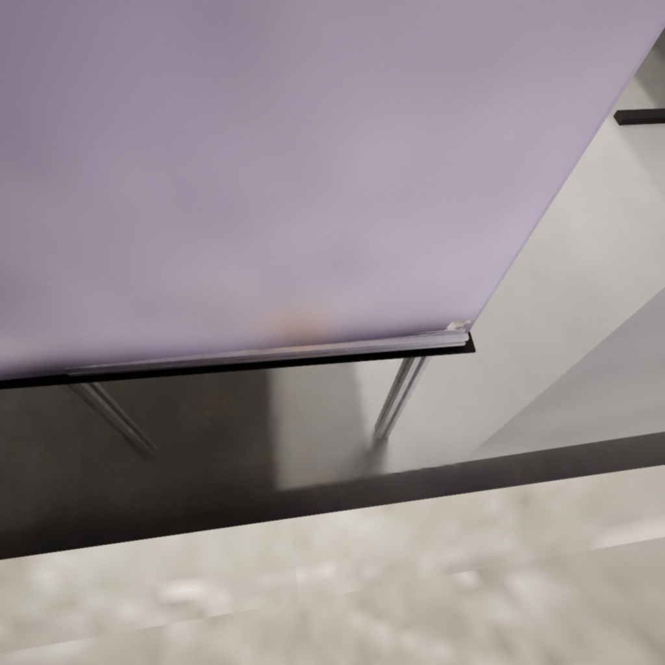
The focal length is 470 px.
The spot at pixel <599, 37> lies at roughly 418 mm from the camera.
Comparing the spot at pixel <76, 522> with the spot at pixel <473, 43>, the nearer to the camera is the spot at pixel <473, 43>.
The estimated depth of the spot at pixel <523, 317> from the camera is 1748 mm.
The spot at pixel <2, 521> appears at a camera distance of 1305 mm.
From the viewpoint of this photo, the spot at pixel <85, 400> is 1006 mm away.
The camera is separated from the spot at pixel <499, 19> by 385 mm.
